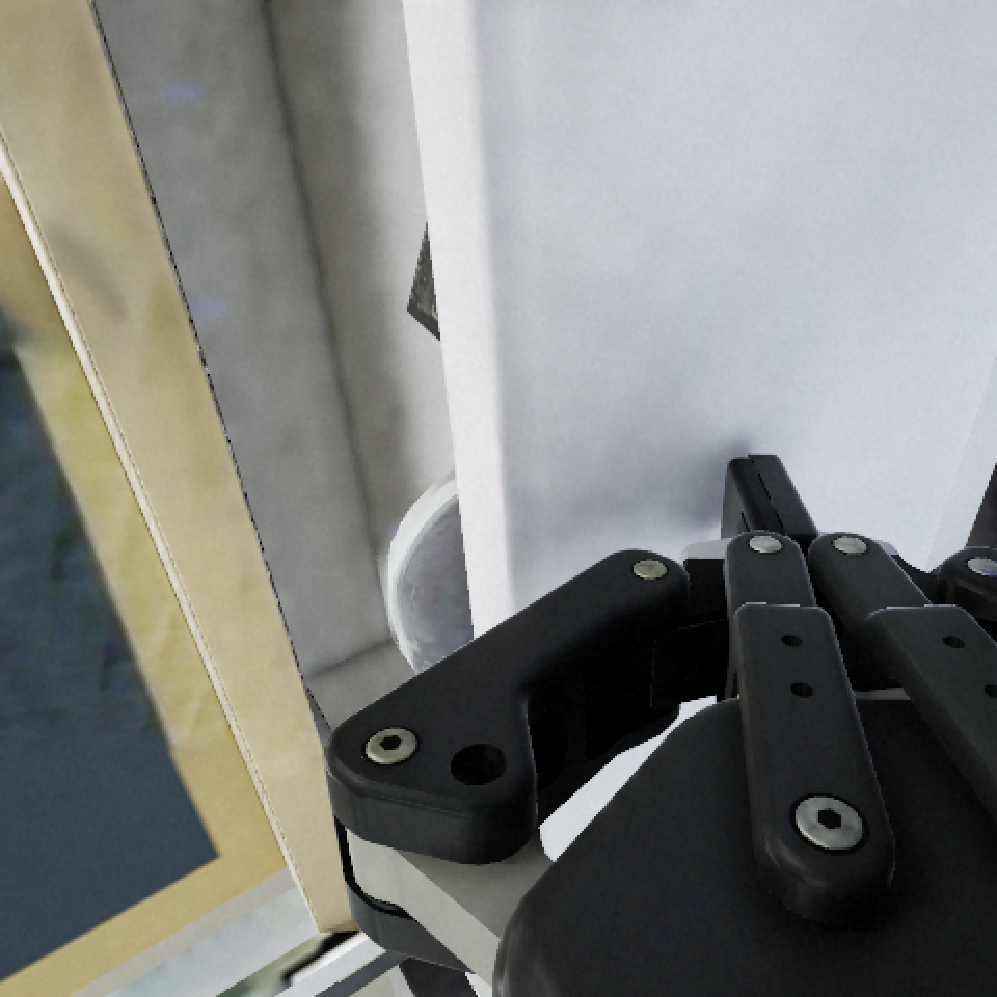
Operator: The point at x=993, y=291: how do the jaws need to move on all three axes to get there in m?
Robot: right by 0.066 meters, up by 0.032 meters and forward by 0.048 meters
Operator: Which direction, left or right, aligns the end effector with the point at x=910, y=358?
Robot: right
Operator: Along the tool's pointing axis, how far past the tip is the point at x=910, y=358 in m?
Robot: 0.033 meters
